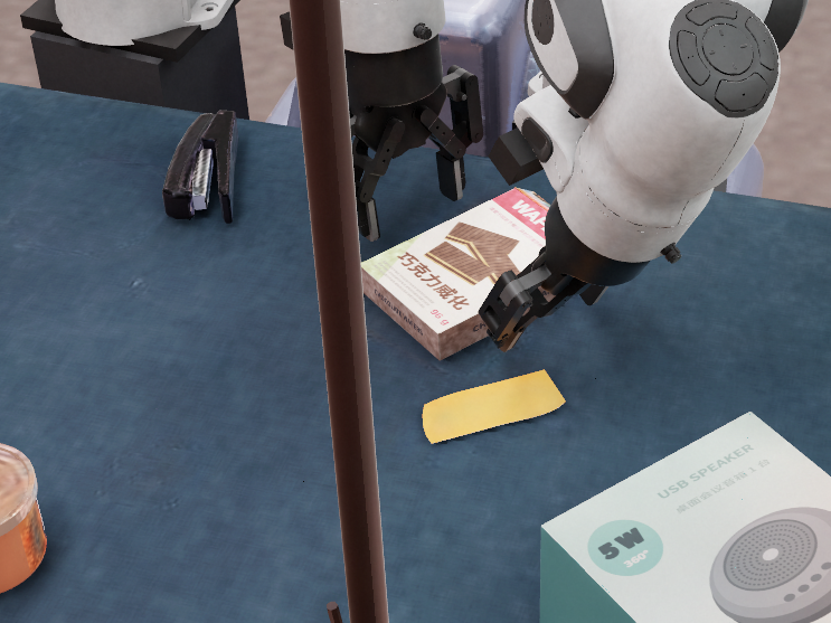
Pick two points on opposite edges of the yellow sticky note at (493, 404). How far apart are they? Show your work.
Physical span ≈ 9.9 cm
Opposite edges: (423, 423), (556, 388)
Span in pixels = sqrt((556 - 423)^2 + (423 - 388)^2) = 138 px
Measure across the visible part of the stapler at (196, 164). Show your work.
Physical span ≈ 5.3 cm
Opposite edges: (170, 162), (234, 167)
Span in pixels = sqrt((234 - 170)^2 + (167 - 162)^2) = 64 px
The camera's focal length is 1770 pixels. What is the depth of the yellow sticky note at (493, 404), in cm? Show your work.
Distance from the camera = focal length * physical span / span in pixels = 1770 * 9.9 / 138 = 127.0 cm
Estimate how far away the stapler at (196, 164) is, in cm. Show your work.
Distance from the camera = focal length * physical span / span in pixels = 1770 * 5.3 / 64 = 146.6 cm
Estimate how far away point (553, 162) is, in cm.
111.8
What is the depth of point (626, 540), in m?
1.007
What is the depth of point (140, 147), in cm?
150.4
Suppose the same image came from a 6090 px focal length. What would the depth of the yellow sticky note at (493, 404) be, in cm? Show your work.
Distance from the camera = focal length * physical span / span in pixels = 6090 * 9.9 / 138 = 436.9 cm
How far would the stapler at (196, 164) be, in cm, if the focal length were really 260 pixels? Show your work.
Distance from the camera = focal length * physical span / span in pixels = 260 * 5.3 / 64 = 21.5 cm
